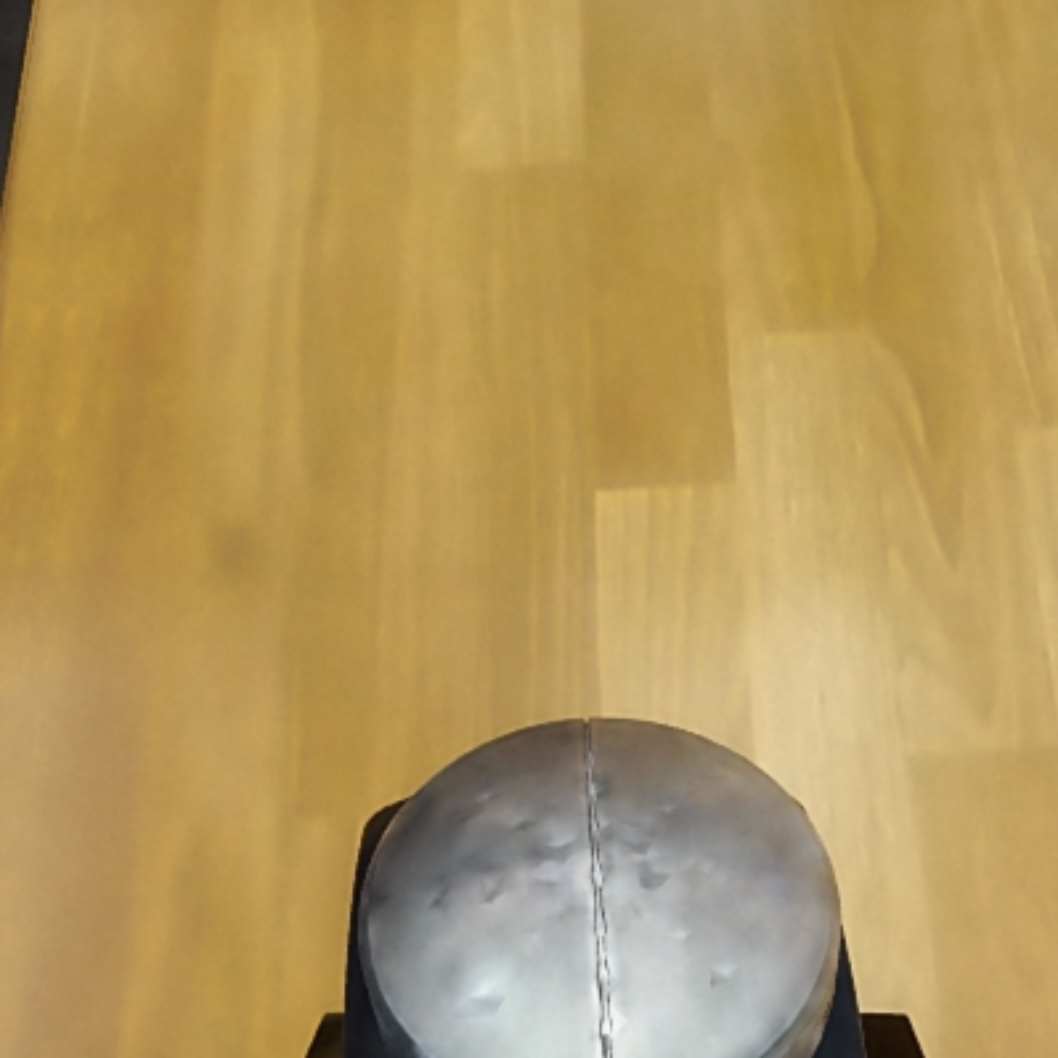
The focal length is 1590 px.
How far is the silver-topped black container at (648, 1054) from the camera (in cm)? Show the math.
Actual span ~ 3.5 cm
Opposite edges: (342, 1054), (866, 1054)
Span in the image = 866 - 342 = 524 px
Depth = focal length * actual span / span in the image = 1590 * 3.5 / 524 = 10.6 cm
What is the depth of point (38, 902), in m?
0.274
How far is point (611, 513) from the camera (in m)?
0.300
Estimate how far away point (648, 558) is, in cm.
29.6
